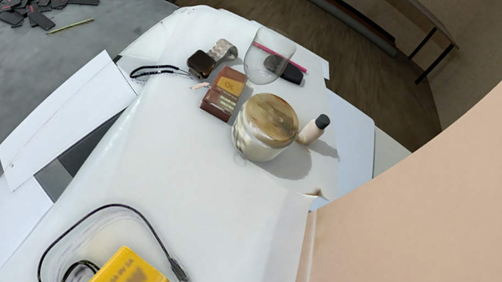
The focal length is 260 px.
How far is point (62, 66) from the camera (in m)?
0.33
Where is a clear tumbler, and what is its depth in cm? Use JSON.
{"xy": [279, 50], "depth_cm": 36.5}
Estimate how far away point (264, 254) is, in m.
0.22
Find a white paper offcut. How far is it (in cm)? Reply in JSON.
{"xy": [55, 114], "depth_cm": 28.1}
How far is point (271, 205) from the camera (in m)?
0.27
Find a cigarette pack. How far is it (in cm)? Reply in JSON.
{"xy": [231, 86], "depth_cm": 33.6}
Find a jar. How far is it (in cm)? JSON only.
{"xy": [276, 118], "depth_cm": 28.0}
